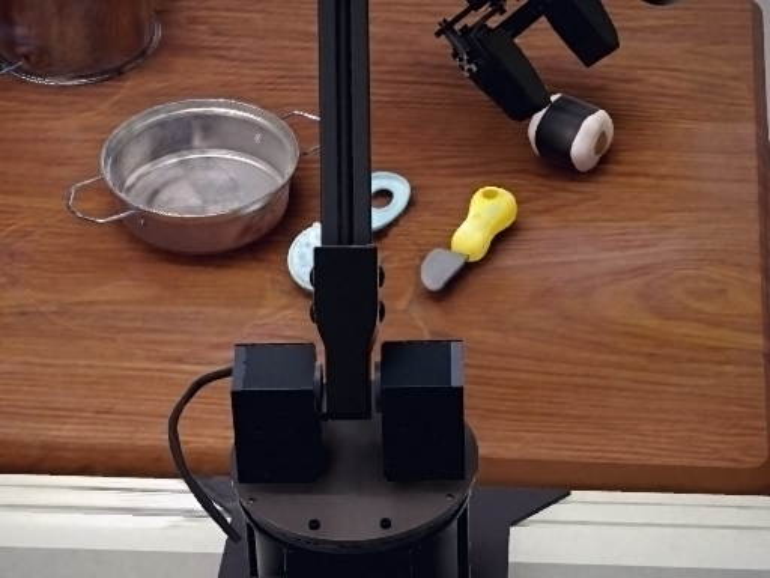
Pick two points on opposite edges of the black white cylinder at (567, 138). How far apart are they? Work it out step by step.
Actual size ~ 3.4 cm
Endpoints: (558, 163), (582, 102)
Size in pixels = sqrt((582 - 558)**2 + (163 - 102)**2) = 66 px
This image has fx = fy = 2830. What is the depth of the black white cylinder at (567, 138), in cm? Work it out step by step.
Distance from the camera = focal length * actual size / size in pixels = 2830 * 3.4 / 66 = 145.8 cm
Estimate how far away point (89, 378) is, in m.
1.36
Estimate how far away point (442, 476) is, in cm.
113.2
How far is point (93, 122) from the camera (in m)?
1.53
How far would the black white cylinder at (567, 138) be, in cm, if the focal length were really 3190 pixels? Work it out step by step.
Distance from the camera = focal length * actual size / size in pixels = 3190 * 3.4 / 66 = 164.3 cm
